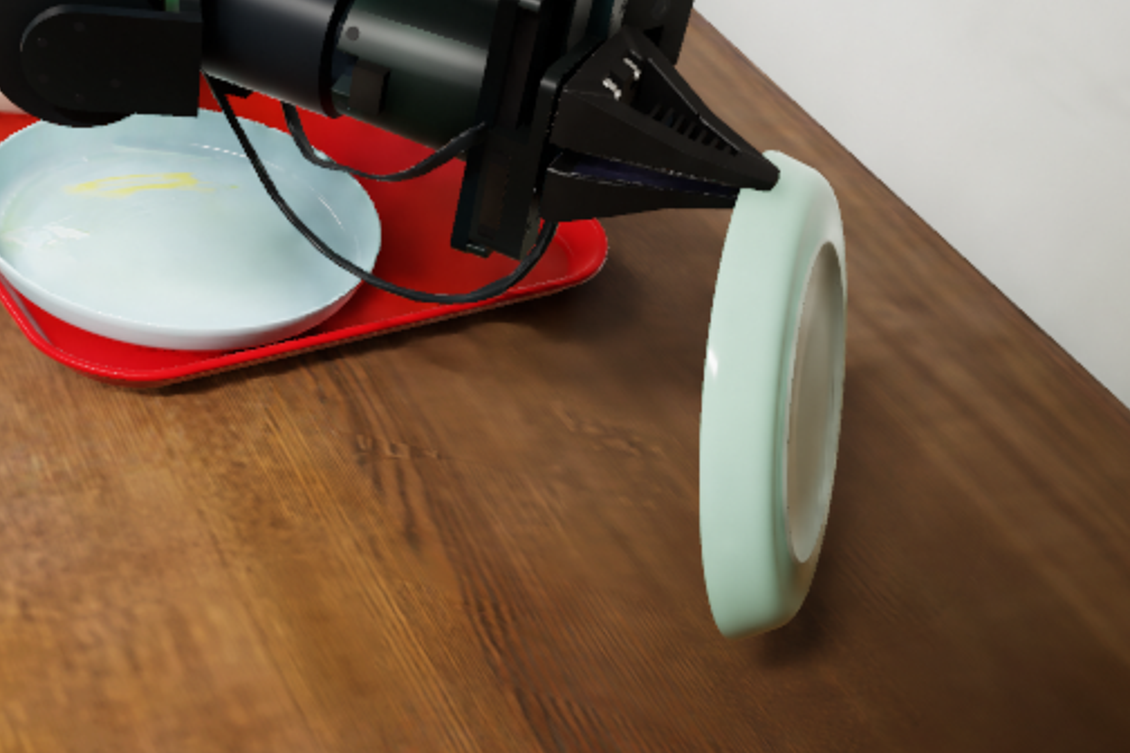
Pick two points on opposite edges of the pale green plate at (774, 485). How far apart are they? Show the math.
Actual span ≈ 17.1 cm
Edge pixels: (754, 636), (791, 157)
Apparent span = √((791 − 754)² + (636 − 157)²) = 480 px
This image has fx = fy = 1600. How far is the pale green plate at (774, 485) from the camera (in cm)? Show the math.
Distance = focal length × actual span / apparent span = 1600 × 17.1 / 480 = 57.0 cm
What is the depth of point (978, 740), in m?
0.648
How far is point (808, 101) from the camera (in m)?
1.030
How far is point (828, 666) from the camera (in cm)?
65.9
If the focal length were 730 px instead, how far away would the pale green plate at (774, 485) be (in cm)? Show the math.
Distance = focal length × actual span / apparent span = 730 × 17.1 / 480 = 26.0 cm
